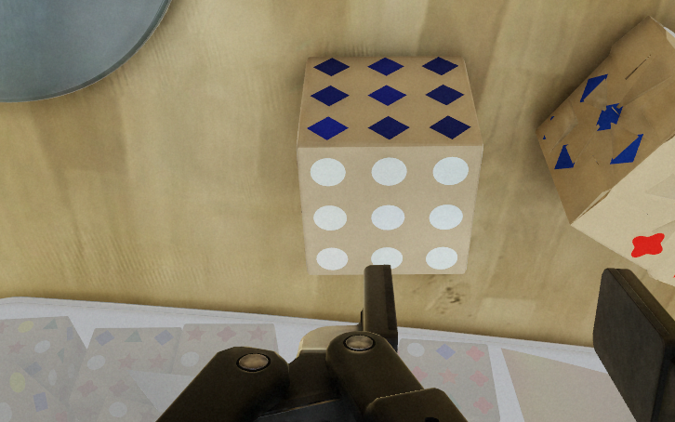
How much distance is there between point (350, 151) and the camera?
0.20 meters

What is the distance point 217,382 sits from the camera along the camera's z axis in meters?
0.11

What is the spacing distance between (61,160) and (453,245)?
16.1 cm

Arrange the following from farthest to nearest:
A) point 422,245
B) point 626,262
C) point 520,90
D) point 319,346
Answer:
point 626,262
point 520,90
point 422,245
point 319,346

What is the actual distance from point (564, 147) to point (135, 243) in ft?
0.61

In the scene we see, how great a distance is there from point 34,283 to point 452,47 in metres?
0.22

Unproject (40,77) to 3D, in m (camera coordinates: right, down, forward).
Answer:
(-0.102, -0.046, 0.240)

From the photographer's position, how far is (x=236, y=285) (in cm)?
32.5

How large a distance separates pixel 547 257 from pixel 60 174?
212 mm

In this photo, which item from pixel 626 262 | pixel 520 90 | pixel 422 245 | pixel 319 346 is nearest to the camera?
pixel 319 346

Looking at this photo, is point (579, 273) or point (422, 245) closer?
point (422, 245)

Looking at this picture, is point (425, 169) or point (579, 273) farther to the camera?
point (579, 273)

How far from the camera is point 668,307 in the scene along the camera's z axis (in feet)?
1.08

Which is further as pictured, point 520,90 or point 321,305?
point 321,305

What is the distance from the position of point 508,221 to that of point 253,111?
0.12m

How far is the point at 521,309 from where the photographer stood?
13.07 inches

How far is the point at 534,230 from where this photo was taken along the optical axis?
29.8 cm

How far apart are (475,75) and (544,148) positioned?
0.04 metres

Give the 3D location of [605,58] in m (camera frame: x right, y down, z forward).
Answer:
(0.095, -0.054, 0.244)

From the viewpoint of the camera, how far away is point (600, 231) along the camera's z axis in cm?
22.2

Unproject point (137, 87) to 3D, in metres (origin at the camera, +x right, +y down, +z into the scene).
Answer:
(-0.074, -0.045, 0.256)

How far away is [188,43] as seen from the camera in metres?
0.24

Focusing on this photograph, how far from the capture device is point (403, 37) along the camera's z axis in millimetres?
241
